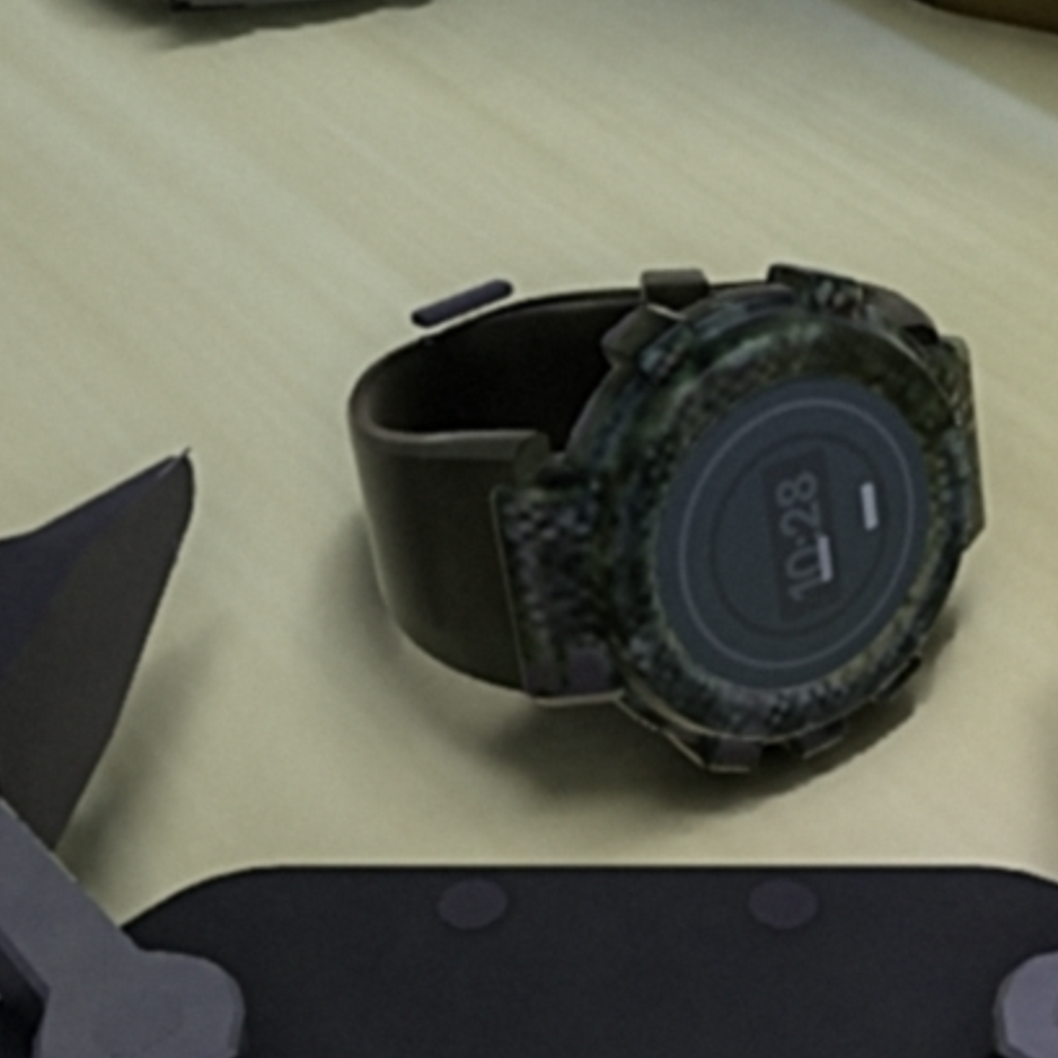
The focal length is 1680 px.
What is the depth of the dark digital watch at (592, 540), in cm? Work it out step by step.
Real size ≈ 6.9 cm
Edge pixels: (380, 584), (979, 462)
Apparent size = √((979 − 380)² + (584 − 462)²) = 611 px
Distance = focal length × real size / apparent size = 1680 × 6.9 / 611 = 19.0 cm
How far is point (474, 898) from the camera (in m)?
0.109
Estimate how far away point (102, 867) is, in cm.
17.8
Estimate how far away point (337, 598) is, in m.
0.207
